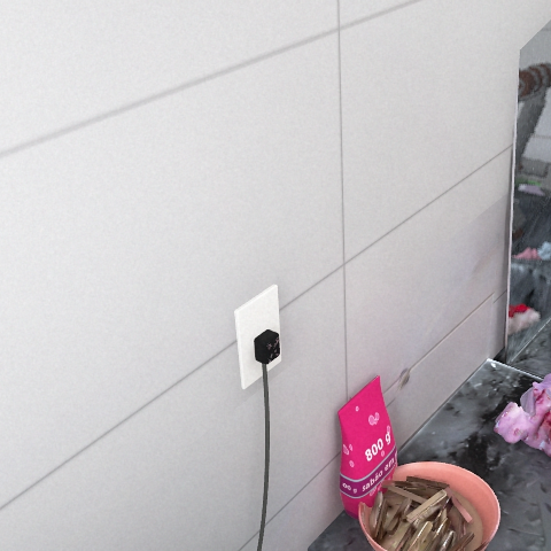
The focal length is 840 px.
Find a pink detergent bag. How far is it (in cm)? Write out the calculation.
Position in the image: (373, 459)
Edges: (366, 384), (368, 507)
Size in the image = √((368 − 366)² + (507 − 384)²) = 123 px
Physical size ≈ 19.3 cm
Distance from the camera = focal length × physical size / size in the image = 840 × 19.3 / 123 = 131.8 cm
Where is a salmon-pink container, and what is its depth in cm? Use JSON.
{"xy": [484, 509], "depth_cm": 130.2}
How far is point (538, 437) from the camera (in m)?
1.483
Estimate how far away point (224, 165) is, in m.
0.907
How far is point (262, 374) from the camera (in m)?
1.066
